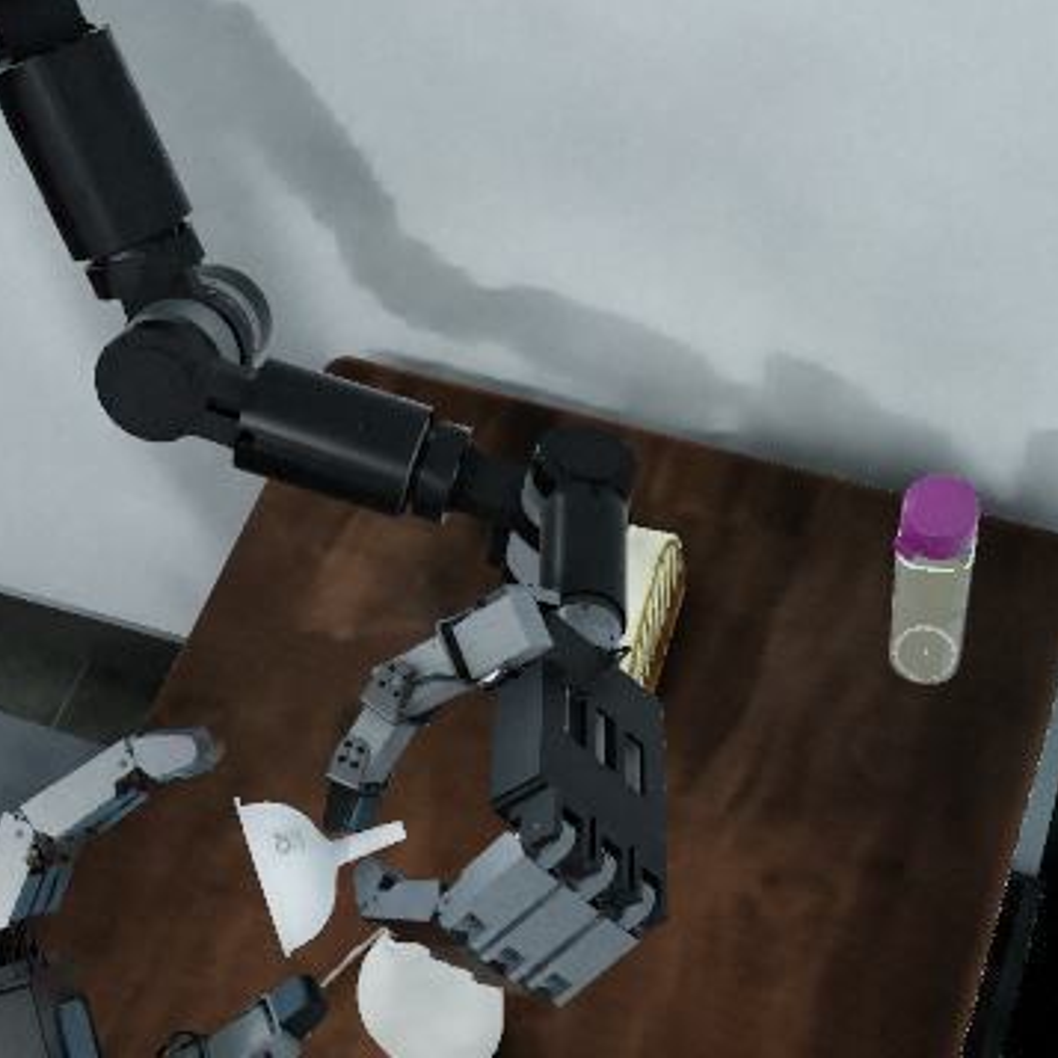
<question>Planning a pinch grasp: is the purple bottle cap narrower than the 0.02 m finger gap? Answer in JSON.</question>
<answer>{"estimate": false}</answer>
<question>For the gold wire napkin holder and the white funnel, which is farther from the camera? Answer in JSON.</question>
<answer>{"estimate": "gold wire napkin holder"}</answer>
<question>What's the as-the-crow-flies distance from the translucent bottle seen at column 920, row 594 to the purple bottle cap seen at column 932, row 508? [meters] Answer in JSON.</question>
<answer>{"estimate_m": 0.08}</answer>
